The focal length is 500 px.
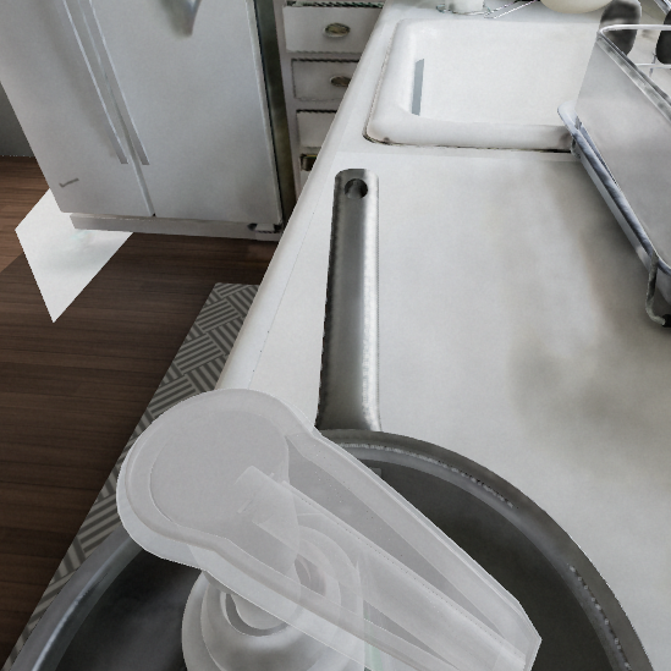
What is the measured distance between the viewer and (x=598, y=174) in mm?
407

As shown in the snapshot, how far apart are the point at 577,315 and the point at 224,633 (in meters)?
0.327

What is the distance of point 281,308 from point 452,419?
0.146m

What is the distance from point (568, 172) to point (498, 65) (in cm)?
62.1

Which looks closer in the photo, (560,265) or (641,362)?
(641,362)

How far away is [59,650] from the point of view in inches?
5.25

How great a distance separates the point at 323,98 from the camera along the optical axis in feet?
5.911

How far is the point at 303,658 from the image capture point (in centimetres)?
6.9

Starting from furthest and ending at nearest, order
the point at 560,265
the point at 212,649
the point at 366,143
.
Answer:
the point at 366,143, the point at 560,265, the point at 212,649

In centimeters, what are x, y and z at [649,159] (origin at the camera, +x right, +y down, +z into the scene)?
(20.6, -11.5, 31.1)

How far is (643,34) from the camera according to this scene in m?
0.901

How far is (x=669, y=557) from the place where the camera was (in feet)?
0.693

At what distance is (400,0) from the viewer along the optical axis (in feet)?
4.049

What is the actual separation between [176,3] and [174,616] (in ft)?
5.879

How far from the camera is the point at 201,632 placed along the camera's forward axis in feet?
0.247

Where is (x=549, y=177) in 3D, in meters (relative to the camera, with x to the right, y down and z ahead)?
(0.218, -0.160, 0.491)

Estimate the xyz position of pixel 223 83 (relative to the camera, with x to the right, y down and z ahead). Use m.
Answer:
(-0.360, -0.822, 1.673)

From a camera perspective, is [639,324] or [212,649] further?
[639,324]

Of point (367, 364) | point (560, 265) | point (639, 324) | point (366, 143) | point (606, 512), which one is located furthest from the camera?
point (366, 143)

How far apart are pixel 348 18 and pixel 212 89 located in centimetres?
49.8

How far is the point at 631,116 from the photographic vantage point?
1.133ft

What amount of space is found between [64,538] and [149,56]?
1.432 meters

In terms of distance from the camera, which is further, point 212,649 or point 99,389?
point 99,389
